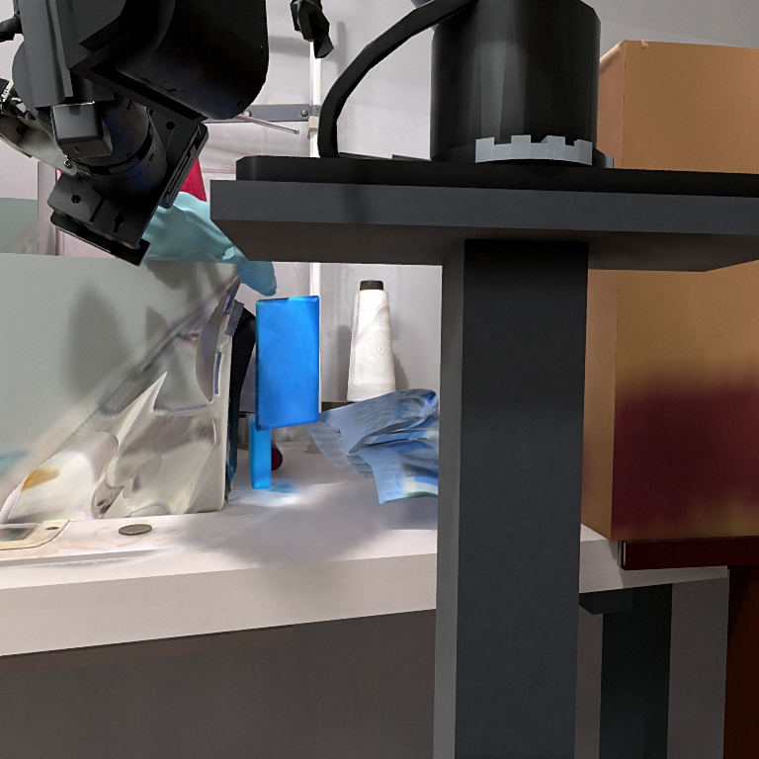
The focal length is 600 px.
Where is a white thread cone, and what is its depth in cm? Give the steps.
Position in the image: (368, 382)
Edges: (351, 340), (392, 340)
Apparent span = 392 - 351 = 41 px
Physical span ≈ 5.9 cm
Depth = focal length · physical span / apparent span = 600 · 5.9 / 41 = 86.3 cm
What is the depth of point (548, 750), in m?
0.220
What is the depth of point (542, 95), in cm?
20.1
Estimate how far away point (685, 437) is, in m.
0.450
